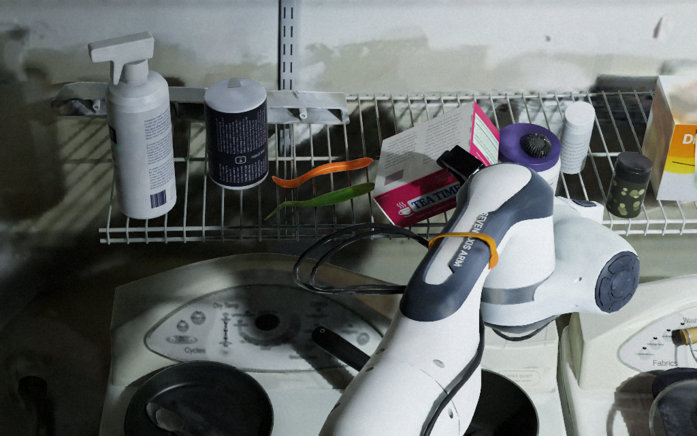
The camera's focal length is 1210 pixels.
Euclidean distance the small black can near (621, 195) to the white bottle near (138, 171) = 2 ft
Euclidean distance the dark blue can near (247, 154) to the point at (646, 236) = 3 ft
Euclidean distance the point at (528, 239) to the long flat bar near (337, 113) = 2 ft
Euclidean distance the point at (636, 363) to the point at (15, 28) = 3 ft
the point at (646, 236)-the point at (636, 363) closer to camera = the point at (636, 363)
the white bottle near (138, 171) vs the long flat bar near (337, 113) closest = the white bottle
